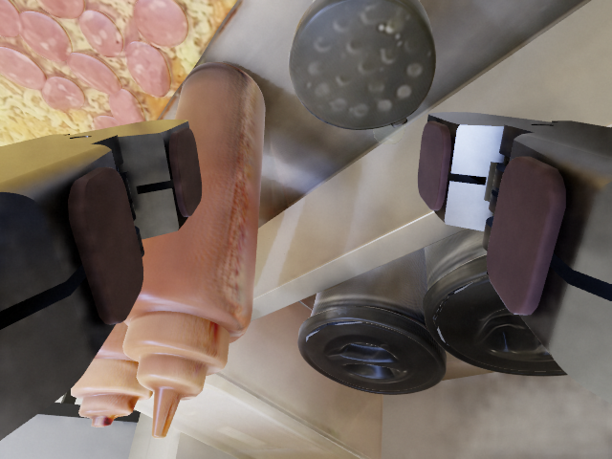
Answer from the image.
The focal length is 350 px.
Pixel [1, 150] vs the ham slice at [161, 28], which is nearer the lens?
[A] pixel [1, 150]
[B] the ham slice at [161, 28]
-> A
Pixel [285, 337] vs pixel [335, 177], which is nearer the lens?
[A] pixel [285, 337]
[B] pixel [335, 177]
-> B
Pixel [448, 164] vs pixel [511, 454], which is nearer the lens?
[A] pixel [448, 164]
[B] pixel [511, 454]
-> A
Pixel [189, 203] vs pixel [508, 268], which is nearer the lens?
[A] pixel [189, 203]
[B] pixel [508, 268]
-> B
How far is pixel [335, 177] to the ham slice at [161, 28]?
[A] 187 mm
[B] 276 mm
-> A
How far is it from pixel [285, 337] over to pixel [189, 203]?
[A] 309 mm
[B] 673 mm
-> A
